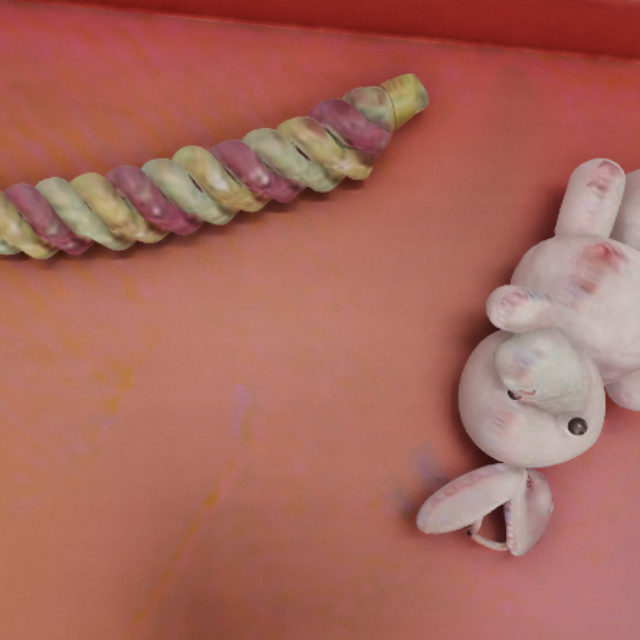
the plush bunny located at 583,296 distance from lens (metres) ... 0.168
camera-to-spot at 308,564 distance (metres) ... 0.189
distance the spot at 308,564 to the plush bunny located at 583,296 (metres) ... 0.106
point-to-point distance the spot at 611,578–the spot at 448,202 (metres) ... 0.126
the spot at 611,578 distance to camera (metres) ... 0.200
